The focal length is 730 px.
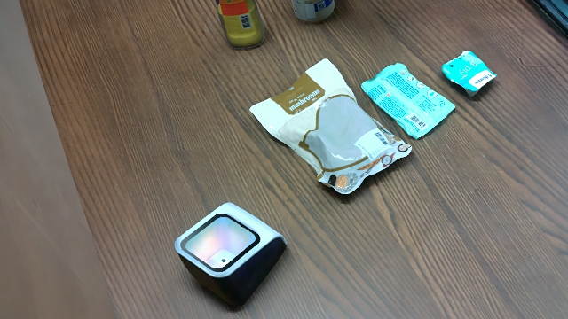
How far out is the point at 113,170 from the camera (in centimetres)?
108.1

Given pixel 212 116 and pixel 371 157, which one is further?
pixel 212 116

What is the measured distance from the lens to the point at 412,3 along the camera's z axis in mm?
1161

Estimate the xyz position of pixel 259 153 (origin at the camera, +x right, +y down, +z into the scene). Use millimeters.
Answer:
(-35, -8, 1051)

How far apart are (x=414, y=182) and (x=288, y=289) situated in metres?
0.222

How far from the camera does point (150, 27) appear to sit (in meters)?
1.238

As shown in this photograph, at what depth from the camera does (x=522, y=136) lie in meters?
0.990

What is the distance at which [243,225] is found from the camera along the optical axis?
915 mm

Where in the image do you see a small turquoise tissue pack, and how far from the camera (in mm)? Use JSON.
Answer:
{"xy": [468, 72], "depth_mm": 1035}

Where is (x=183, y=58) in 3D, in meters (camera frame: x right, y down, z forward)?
(-0.163, -0.163, 1.183)

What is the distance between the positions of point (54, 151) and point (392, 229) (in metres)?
0.483

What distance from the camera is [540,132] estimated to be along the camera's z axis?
0.989 meters

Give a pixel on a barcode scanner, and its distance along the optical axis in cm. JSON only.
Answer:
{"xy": [231, 243], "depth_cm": 92.9}

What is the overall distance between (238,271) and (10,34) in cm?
54.2

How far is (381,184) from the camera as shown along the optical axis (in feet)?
3.237

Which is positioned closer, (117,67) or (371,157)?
(371,157)

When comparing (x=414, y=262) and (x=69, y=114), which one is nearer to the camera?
(x=414, y=262)

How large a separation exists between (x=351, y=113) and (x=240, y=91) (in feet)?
0.632

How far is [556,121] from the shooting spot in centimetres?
99.3
